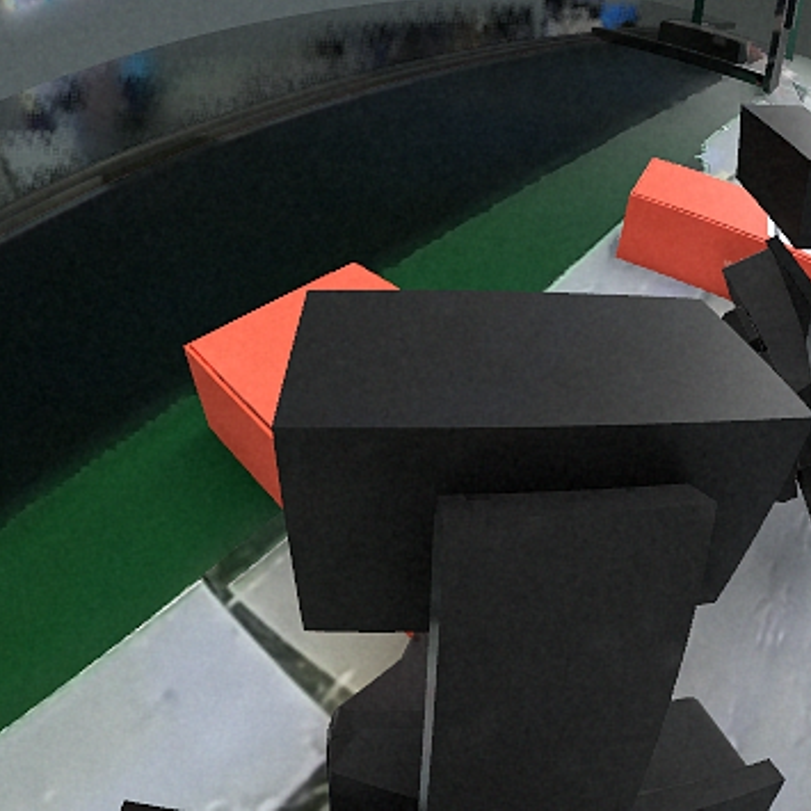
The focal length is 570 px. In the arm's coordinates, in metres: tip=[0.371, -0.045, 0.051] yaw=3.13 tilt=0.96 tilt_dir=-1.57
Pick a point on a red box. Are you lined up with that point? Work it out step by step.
Red box: pixel (247, 439)
Where the gripper would land if lowered vertically: (418, 661)
Gap right in the picture ≈ -0.063 m
Gap up in the picture ≈ 0.075 m
Picture right, in the arm's axes = (cos(yaw), sin(yaw)) = (cos(3.13), sin(3.13)) = (-1.000, 0.012)
Picture up, in the arm's axes = (-sin(yaw), cos(yaw)) = (-0.012, -1.000)
Move = gap right · picture right + gap up · picture up = -0.063 · (-1.000, 0.012) + 0.075 · (-0.012, -1.000) = (0.062, -0.076) m
Goal = tip + move = (0.371, -0.045) + (0.062, -0.076) = (0.433, -0.121) m
Distance to move = √(0.062² + (-0.076)²) = 0.098 m
Lined up (within 0.02 m)? 0.098 ≥ 0.02, so no
